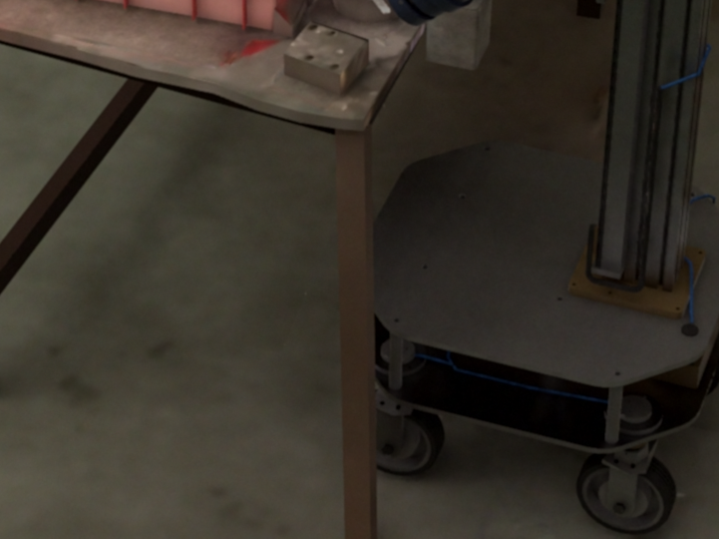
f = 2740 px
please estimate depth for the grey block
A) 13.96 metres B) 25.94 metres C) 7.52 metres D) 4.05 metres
D
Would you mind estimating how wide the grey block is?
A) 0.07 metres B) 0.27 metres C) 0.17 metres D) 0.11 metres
D
